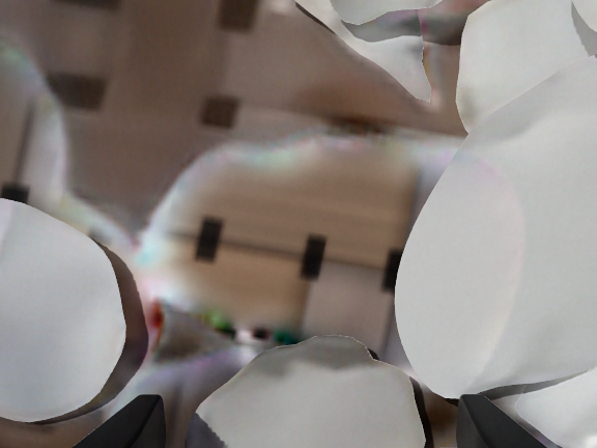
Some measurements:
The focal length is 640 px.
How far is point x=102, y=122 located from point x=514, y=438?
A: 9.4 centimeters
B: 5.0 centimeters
A: 9.4 centimeters

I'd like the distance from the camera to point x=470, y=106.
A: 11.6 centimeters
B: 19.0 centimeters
A: 11.6 centimeters

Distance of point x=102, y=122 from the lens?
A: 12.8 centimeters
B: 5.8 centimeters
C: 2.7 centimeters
A: 12.8 centimeters

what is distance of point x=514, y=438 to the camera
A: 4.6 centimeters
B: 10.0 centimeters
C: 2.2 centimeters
B: 10.0 centimeters

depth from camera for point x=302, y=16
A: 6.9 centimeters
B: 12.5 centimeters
B: 12.5 centimeters

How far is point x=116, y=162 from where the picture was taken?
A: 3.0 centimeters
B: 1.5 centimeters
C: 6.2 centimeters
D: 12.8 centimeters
D: 12.8 centimeters

